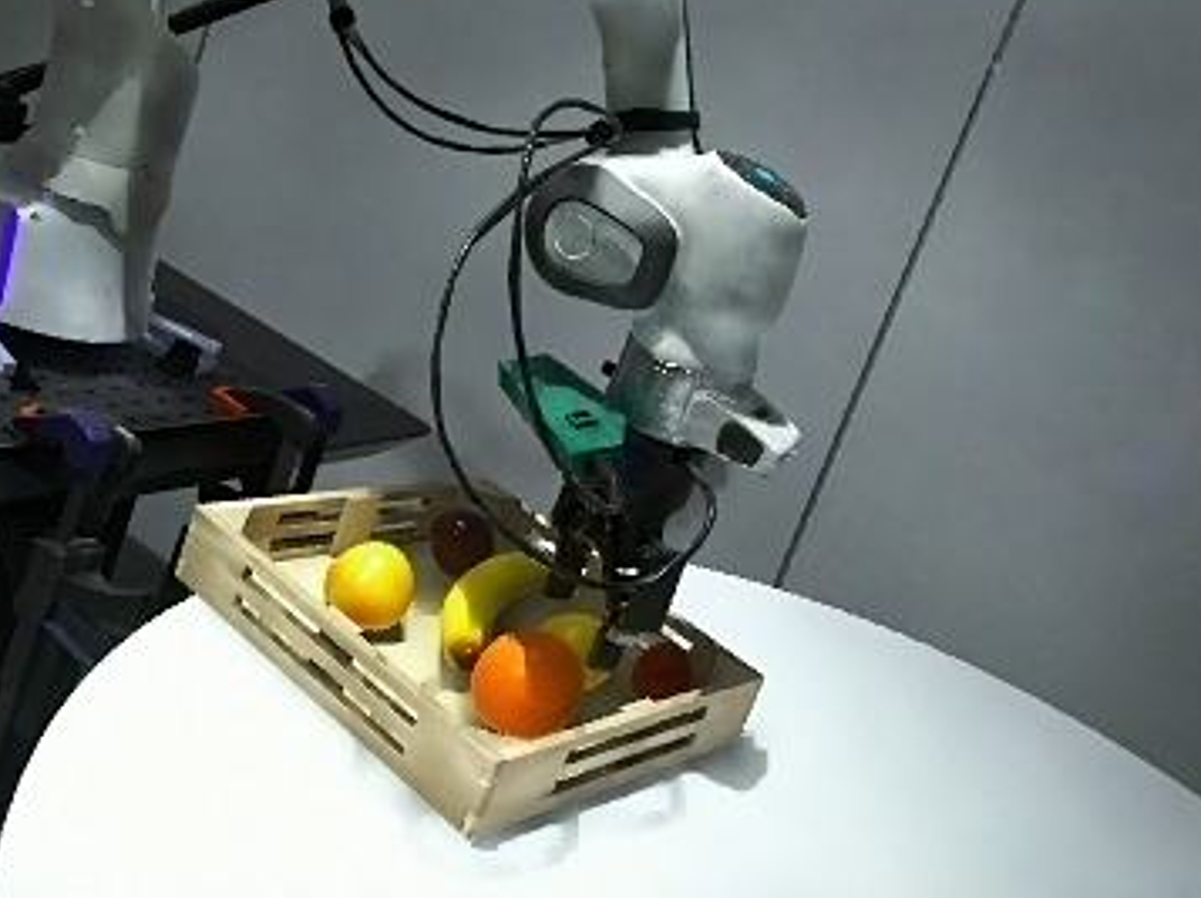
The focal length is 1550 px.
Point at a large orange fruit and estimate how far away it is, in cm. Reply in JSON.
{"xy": [529, 664], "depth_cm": 97.3}
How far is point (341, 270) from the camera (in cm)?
234.0
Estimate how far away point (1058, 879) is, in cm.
109.6
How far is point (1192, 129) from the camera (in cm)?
176.3
